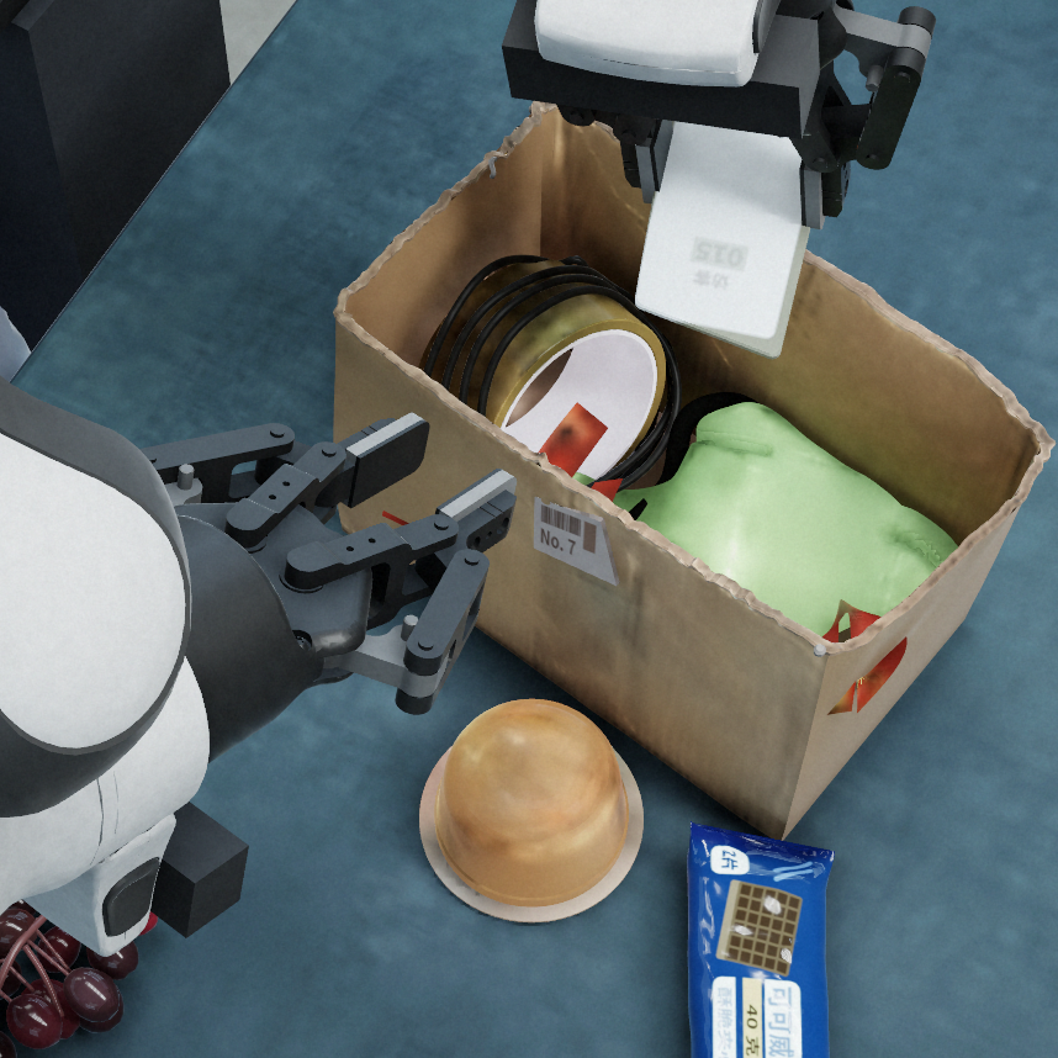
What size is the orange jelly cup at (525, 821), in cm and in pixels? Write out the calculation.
True size ≈ 8.6 cm
Opposite edges: (454, 893), (607, 740)
Apparent size = √((607 − 454)² + (893 − 740)²) = 216 px
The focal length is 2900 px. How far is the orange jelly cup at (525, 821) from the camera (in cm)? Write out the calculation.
Distance = focal length × true size / apparent size = 2900 × 8.6 / 216 = 115.5 cm
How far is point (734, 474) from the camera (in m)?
1.134
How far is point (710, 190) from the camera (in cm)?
102.3
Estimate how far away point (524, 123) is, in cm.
110.5
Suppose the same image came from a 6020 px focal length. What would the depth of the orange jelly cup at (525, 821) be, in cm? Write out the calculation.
Distance = focal length × true size / apparent size = 6020 × 8.6 / 216 = 239.7 cm
